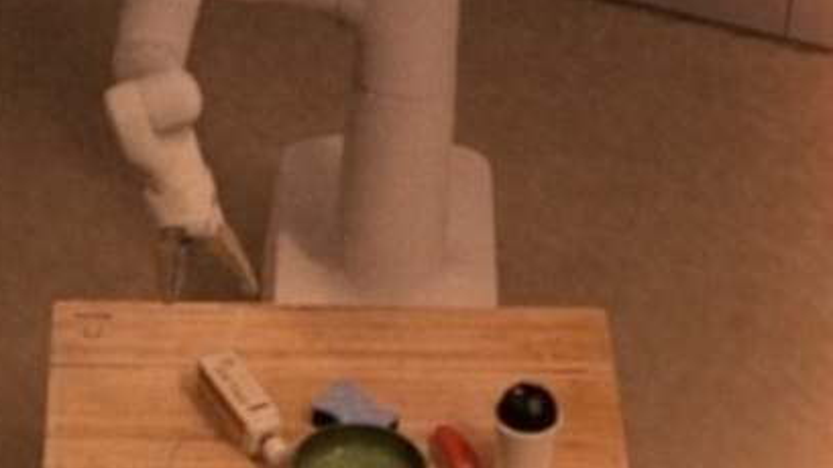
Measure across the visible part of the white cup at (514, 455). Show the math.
Physical span ≈ 7.4 cm
Opposite edges: (494, 453), (549, 459)
Span in pixels = √((549 − 494)² + (459 − 453)²) = 55 px
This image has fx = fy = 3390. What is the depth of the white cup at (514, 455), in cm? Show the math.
Distance from the camera = focal length × physical span ÷ span in pixels = 3390 × 7.4 ÷ 55 = 456.1 cm
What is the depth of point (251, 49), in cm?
626.2
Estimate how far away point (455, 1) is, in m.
4.937
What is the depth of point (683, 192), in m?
5.965
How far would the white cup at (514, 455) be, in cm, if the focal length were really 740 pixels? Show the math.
Distance from the camera = focal length × physical span ÷ span in pixels = 740 × 7.4 ÷ 55 = 99.6 cm
